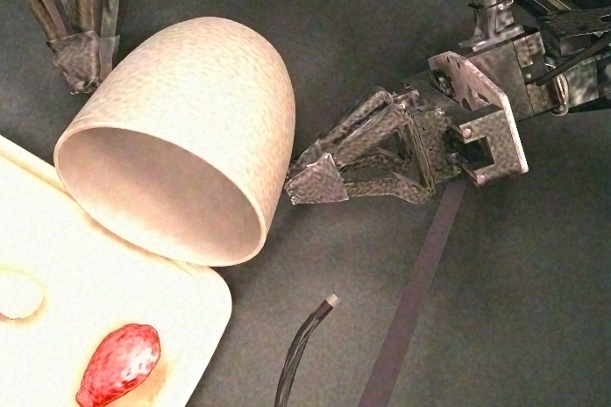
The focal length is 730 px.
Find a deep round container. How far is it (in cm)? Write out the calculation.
Position in the image: (168, 146)
Edges: (142, 248), (218, 17)
Apparent size = √((218 − 142)² + (248 − 17)²) = 243 px
True size ≈ 14.7 cm
Depth = focal length × true size / apparent size = 730 × 14.7 / 243 = 44.2 cm
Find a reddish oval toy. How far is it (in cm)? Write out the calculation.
Position in the image: (130, 356)
Edges: (94, 352), (141, 383)
Apparent size = √((141 − 94)² + (383 − 352)²) = 56 px
True size ≈ 3.2 cm
Depth = focal length × true size / apparent size = 730 × 3.2 / 56 = 41.7 cm
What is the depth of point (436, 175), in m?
0.387
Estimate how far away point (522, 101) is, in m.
0.406
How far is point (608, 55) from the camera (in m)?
0.402
